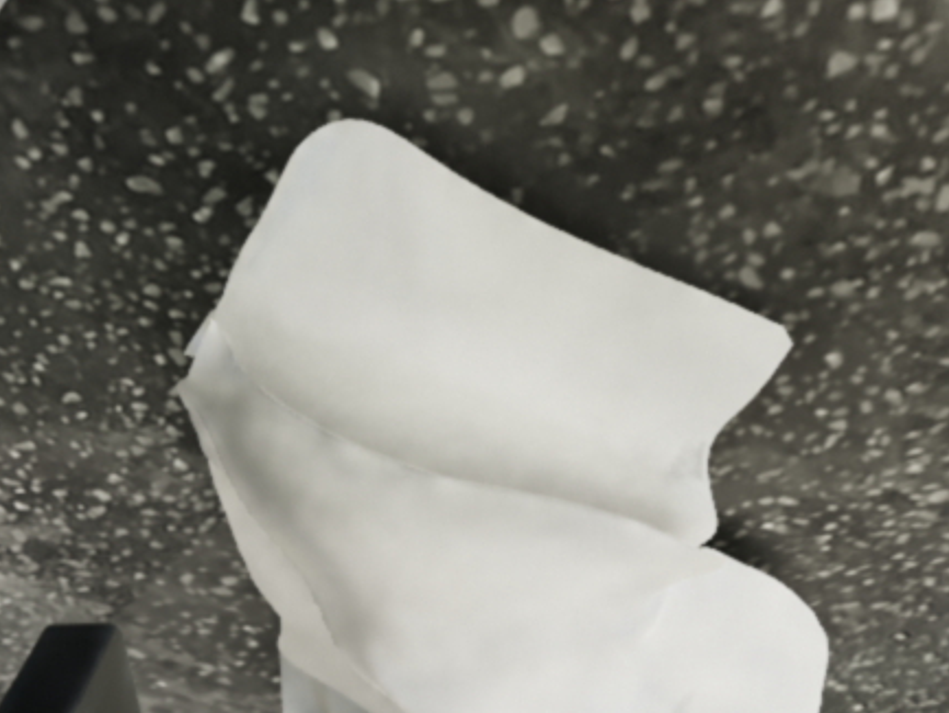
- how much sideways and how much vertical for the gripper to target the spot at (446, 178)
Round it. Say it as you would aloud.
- Left one centimetre / up five centimetres
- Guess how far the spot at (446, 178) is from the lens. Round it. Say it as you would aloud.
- Eleven centimetres
